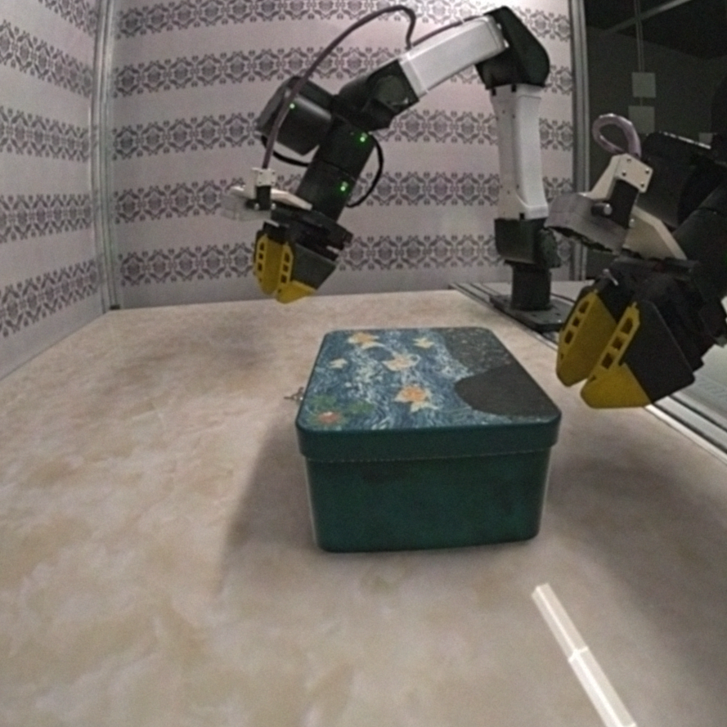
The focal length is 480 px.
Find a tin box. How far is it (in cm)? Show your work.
Position in the image: (443, 441)
Endpoints: (296, 443), (559, 435)
Apparent size = √((559 - 296)² + (443 - 435)²) = 263 px
True size ≈ 12.2 cm
Distance from the camera = focal length · true size / apparent size = 480 · 12.2 / 263 = 22.3 cm
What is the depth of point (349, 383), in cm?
26.1
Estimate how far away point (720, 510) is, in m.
0.241
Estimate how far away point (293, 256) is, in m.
0.459
